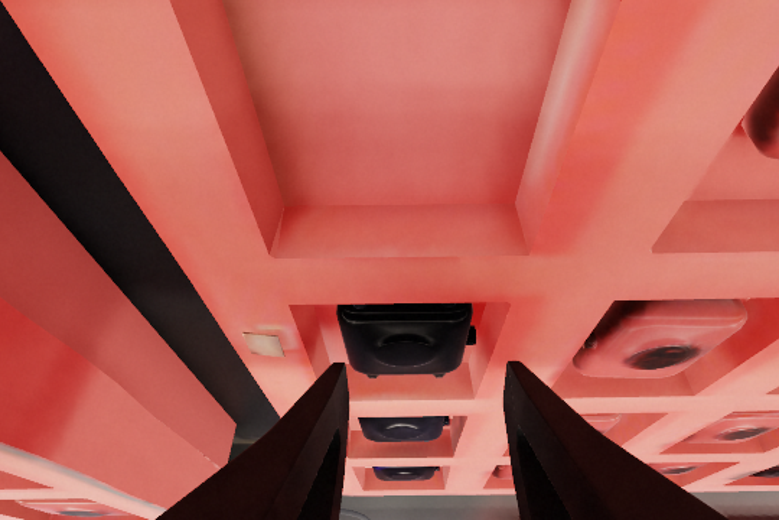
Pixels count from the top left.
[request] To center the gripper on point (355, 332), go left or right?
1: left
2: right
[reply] 1
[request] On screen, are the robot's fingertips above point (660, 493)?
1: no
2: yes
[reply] 2
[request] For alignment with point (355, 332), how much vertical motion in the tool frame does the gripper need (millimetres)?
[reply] 7 millimeters up
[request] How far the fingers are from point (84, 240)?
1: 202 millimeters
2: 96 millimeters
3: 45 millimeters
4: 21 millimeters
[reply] 2
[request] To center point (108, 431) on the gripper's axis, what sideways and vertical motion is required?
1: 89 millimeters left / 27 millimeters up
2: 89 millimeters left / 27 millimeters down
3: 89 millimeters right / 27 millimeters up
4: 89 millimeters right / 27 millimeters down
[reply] 2
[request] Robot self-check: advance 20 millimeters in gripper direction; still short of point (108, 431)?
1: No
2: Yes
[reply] 1
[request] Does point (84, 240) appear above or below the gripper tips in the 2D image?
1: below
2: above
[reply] 2
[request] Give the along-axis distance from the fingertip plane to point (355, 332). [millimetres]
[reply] 10 millimeters
